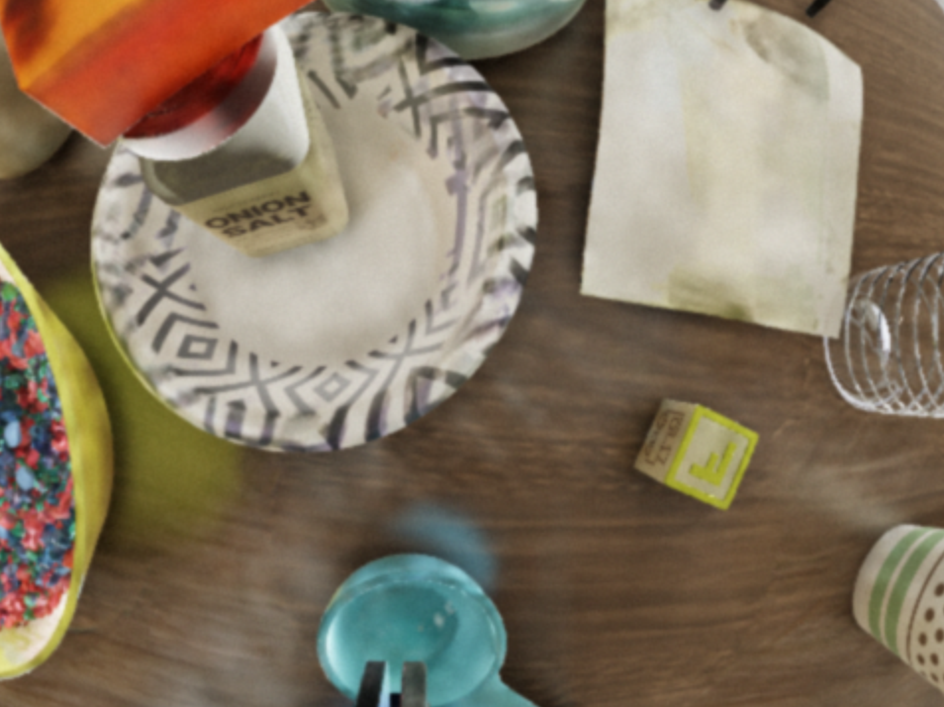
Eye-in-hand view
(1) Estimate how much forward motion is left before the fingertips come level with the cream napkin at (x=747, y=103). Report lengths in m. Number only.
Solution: 0.023
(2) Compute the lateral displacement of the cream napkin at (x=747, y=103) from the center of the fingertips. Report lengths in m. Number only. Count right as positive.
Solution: 0.135
